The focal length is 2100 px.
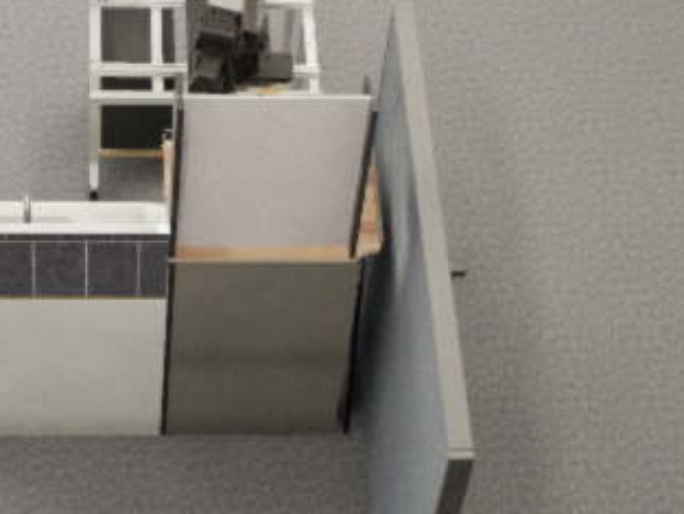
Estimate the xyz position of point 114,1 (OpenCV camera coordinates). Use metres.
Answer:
(-0.466, -0.525, 4.289)

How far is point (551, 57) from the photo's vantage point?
202.78 inches

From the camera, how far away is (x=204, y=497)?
4.280 m

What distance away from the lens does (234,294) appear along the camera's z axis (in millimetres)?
3997

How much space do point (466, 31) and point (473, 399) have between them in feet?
3.592

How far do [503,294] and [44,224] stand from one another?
1.275 metres

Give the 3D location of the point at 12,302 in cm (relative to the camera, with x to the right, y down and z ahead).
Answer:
(-62.8, 8.7, 396.7)

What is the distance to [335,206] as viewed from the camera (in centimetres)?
385.8

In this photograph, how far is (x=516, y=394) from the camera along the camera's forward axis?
14.820ft

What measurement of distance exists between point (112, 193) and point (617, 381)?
3.956ft

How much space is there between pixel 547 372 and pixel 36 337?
1158 millimetres

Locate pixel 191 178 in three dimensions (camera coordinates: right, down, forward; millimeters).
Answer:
(-271, -142, 3764)

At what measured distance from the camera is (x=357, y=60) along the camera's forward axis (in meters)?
5.083

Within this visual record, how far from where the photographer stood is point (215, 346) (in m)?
4.128

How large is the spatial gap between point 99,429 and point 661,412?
120.3cm

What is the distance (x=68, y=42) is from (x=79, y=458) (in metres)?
1.182

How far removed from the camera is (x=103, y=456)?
431.7 cm

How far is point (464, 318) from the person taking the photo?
4631 millimetres
